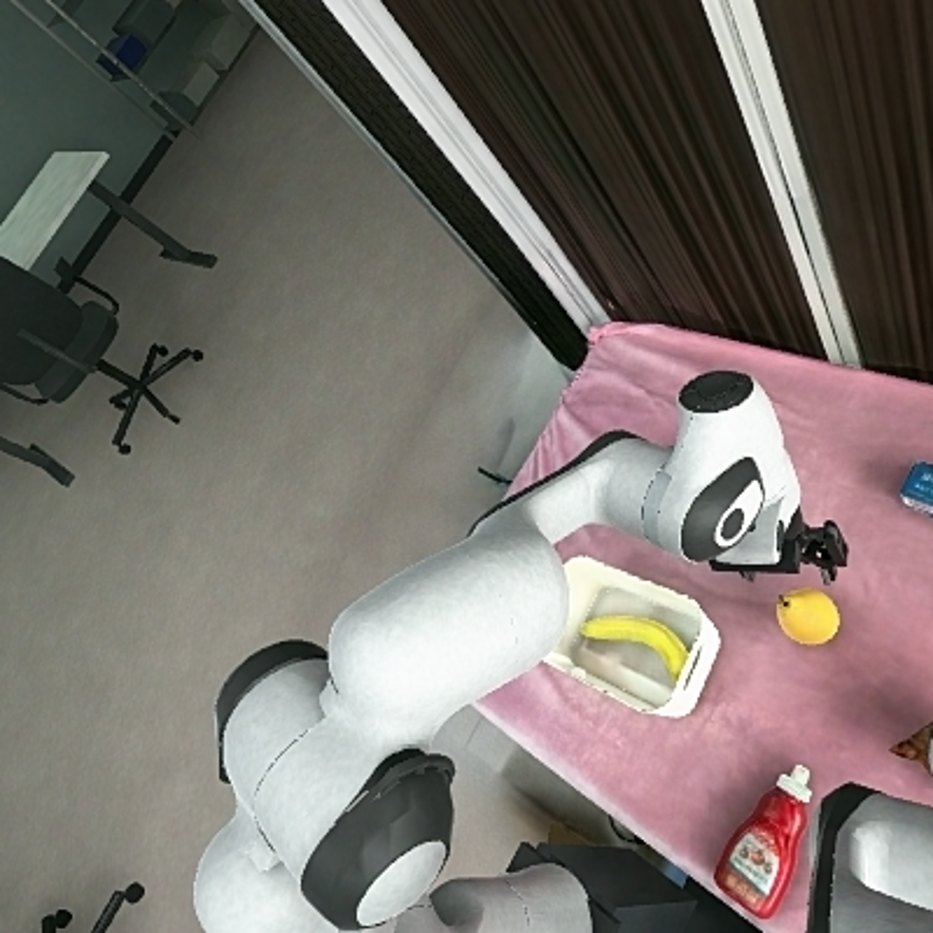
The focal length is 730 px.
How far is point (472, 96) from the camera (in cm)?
132.7
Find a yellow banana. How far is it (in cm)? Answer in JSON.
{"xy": [612, 628], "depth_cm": 109.5}
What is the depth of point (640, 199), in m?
1.161
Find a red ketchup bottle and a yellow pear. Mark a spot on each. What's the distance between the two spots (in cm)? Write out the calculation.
Red ketchup bottle: at (742, 878), depth ~ 86.9 cm
Yellow pear: at (808, 623), depth ~ 92.2 cm
Gap in the image plane ~ 30.5 cm
Depth gap = 92.2 - 86.9 = 5.3 cm
Distance = sqrt(gap in the image plane**2 + depth gap**2) = sqrt(30.5**2 + 5.3**2) = 31.0 cm
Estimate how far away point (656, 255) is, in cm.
132.0
